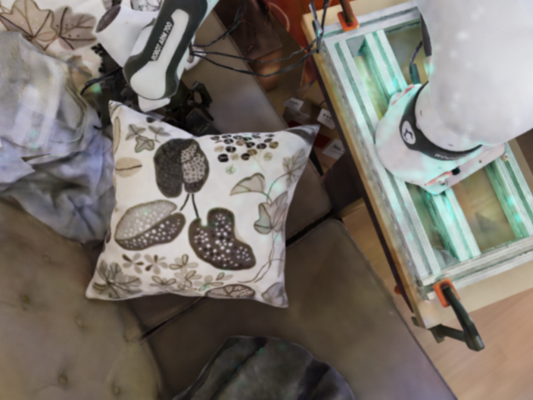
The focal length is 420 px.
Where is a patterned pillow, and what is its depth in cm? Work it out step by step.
Pixel: (203, 247)
Edges: (116, 201), (285, 221)
Apparent size = √((285 - 116)² + (221 - 201)²) = 170 px
True size ≈ 35.2 cm
Depth = focal length · true size / apparent size = 420 · 35.2 / 170 = 87.0 cm
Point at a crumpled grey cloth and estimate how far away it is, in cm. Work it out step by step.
Pixel: (22, 115)
Edges: (10, 202), (83, 71)
Apparent size = √((83 - 10)² + (202 - 71)²) = 150 px
True size ≈ 32.3 cm
Depth = focal length · true size / apparent size = 420 · 32.3 / 150 = 90.4 cm
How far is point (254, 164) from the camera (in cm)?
85.1
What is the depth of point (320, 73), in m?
0.814
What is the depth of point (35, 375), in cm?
73.4
